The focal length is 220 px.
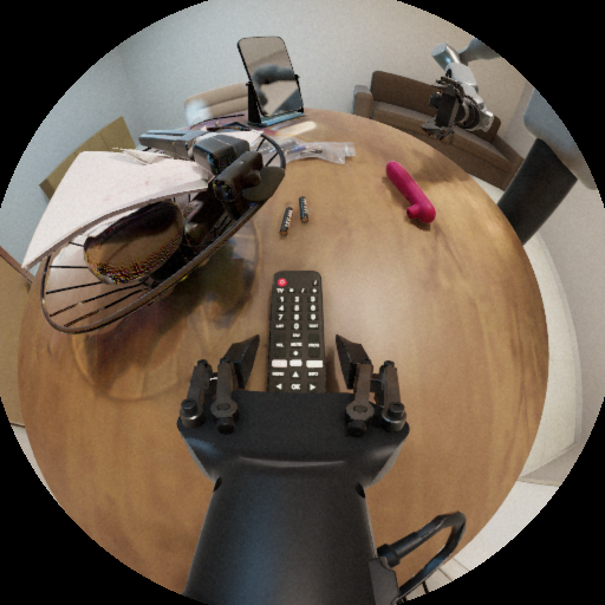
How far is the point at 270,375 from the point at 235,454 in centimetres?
10.7

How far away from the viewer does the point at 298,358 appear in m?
0.169

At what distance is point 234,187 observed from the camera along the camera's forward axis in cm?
12.1

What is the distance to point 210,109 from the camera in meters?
0.503

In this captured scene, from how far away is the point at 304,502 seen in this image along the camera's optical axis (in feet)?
0.112

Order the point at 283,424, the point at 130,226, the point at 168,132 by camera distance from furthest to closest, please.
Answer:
the point at 168,132, the point at 130,226, the point at 283,424

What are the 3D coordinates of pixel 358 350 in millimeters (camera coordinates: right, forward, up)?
(37, 138, -31)

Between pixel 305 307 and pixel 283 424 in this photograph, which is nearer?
pixel 283 424

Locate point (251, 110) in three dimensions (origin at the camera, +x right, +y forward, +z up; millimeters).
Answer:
(-132, 397, 494)

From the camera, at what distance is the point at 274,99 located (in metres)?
0.383

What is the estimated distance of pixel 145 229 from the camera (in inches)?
4.06

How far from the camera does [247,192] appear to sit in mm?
132

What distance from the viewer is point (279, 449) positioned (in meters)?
0.062

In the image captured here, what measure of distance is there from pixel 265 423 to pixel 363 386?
0.143 ft

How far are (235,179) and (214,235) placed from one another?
14.3 cm

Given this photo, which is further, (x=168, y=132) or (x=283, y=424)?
(x=168, y=132)

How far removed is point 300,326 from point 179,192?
0.462 ft
